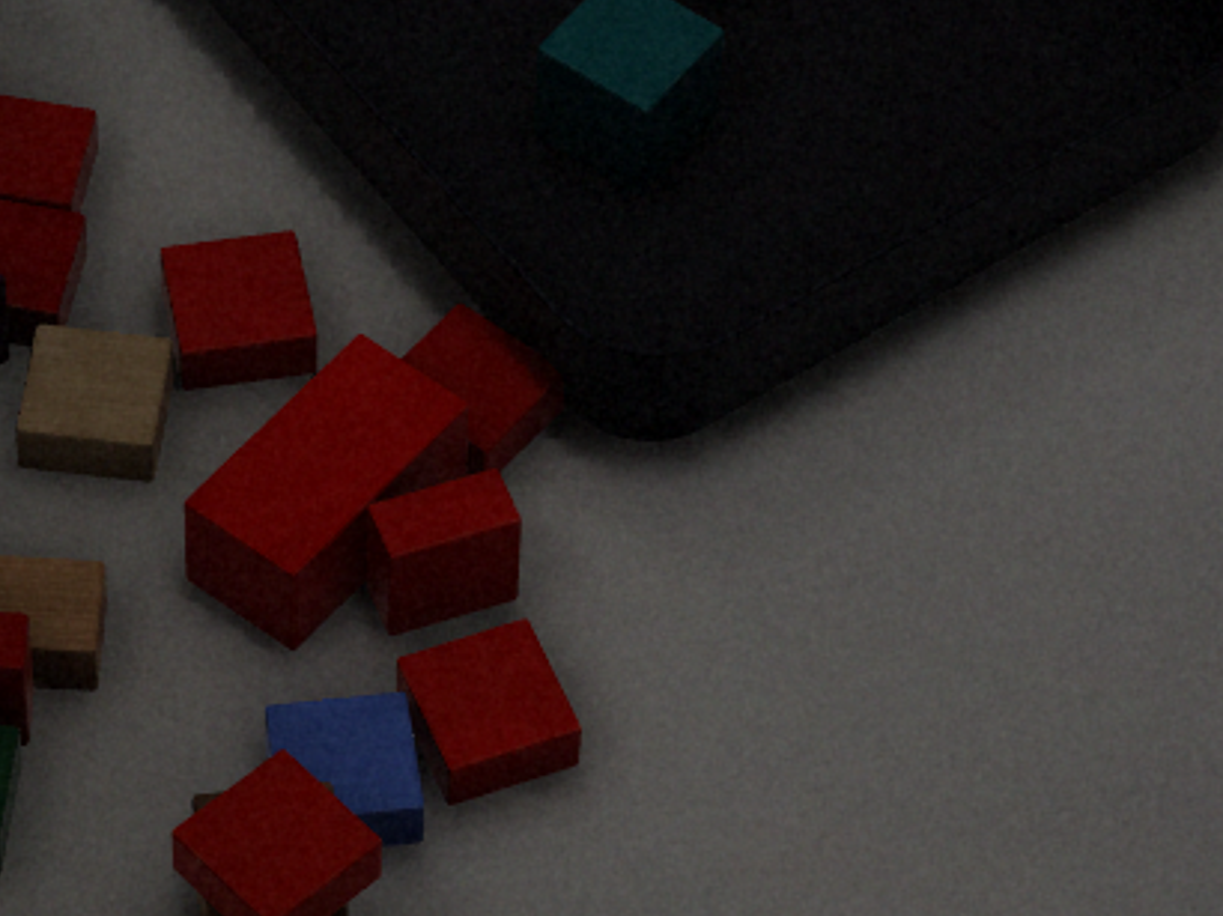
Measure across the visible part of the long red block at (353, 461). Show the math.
Actual size: about 6.4 cm
Edges: (216, 599), (434, 381)
Apparent size = sqrt((434 - 216)^2 + (599 - 381)^2) = 308 px
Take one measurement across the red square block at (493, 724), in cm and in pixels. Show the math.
Actual size: about 3.3 cm
Edges: (465, 636), (513, 784)
Apparent size = sqrt((513 - 465)^2 + (784 - 636)^2) = 156 px
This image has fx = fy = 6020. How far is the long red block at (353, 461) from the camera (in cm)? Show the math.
Distance from the camera = focal length * actual size / apparent size = 6020 * 6.4 / 308 = 125.1 cm
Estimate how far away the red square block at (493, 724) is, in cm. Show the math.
Distance from the camera = focal length * actual size / apparent size = 6020 * 3.3 / 156 = 127.3 cm
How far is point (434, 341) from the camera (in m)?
1.283
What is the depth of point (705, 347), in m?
1.254
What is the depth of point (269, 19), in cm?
131.2
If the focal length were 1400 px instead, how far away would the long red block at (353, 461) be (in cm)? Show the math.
Distance from the camera = focal length * actual size / apparent size = 1400 * 6.4 / 308 = 29.1 cm
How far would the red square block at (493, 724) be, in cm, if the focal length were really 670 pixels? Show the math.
Distance from the camera = focal length * actual size / apparent size = 670 * 3.3 / 156 = 14.2 cm
